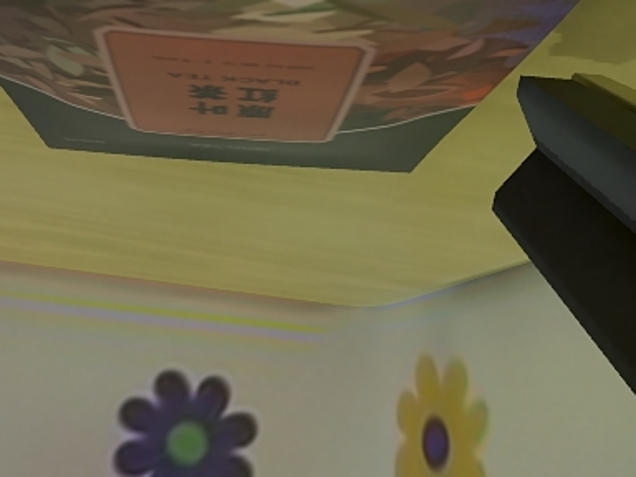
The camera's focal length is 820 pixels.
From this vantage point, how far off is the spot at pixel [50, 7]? Approx. 101 mm
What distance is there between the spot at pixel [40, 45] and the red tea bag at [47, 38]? Approx. 3 mm
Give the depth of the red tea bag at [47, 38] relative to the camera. Approx. 111 mm
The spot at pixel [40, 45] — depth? Approx. 113 mm
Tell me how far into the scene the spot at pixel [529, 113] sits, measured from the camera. Approx. 116 mm
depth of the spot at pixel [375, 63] Approx. 116 mm
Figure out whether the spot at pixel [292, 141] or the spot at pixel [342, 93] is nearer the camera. The spot at pixel [342, 93]
